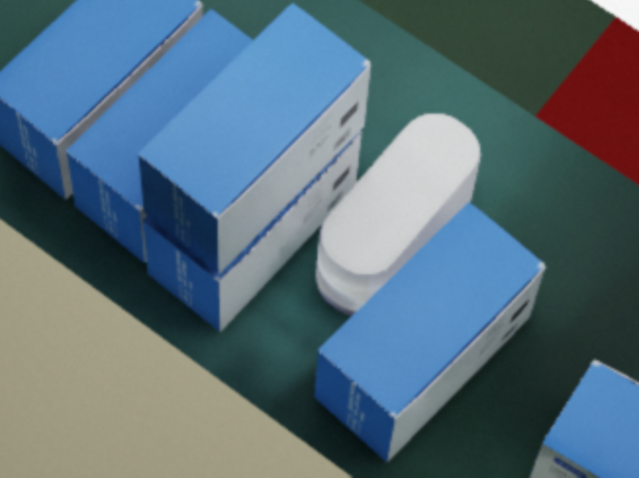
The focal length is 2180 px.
range to the blue box at 391,353 (m) = 1.71
the blue box at 391,353 real-world length (m) = 0.21
